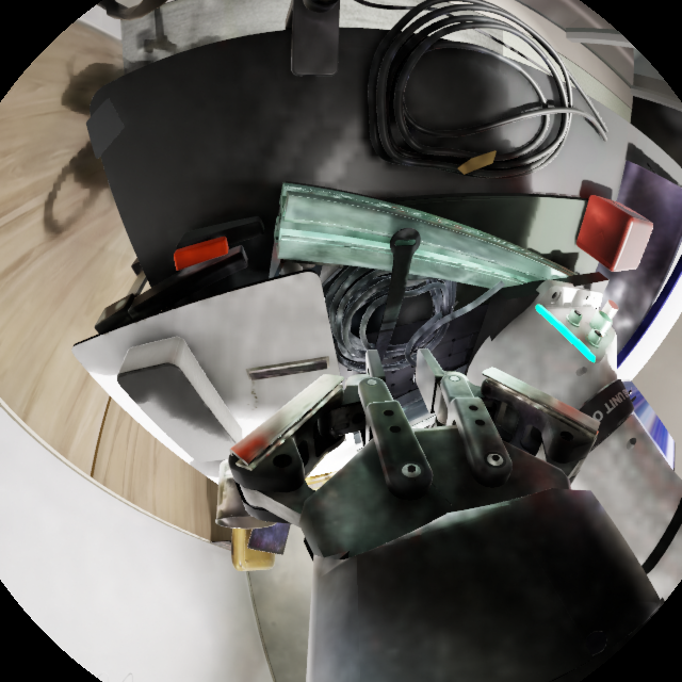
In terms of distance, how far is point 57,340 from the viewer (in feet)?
1.125

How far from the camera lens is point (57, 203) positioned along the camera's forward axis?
327 millimetres

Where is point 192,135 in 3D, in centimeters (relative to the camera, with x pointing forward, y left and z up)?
(13.2, 9.5, 13.0)

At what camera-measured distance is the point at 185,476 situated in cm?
76.4

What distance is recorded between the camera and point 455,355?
1.113ft

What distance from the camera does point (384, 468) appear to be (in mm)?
74

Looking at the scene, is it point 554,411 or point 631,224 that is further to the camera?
point 631,224

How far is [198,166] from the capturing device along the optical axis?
14.8 centimetres

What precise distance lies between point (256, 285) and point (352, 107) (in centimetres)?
13.6

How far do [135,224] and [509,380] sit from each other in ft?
0.810

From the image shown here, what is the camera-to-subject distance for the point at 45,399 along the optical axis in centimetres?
28.7

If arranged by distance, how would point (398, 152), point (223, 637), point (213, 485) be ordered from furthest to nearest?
point (213, 485)
point (223, 637)
point (398, 152)

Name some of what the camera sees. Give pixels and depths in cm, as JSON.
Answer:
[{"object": "cable coil", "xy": [390, 66], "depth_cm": 12.5}, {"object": "red box", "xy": [616, 229], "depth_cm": 19.4}, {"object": "grey block", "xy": [164, 363], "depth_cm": 14.7}]

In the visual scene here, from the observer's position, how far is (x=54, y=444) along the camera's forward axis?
0.928ft

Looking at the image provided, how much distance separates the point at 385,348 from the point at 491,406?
144 mm

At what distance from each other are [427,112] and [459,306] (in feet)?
0.629

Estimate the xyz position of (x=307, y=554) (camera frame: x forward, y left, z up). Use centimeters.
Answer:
(100.3, 14.6, -93.1)

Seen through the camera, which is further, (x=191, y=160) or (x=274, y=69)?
(x=191, y=160)
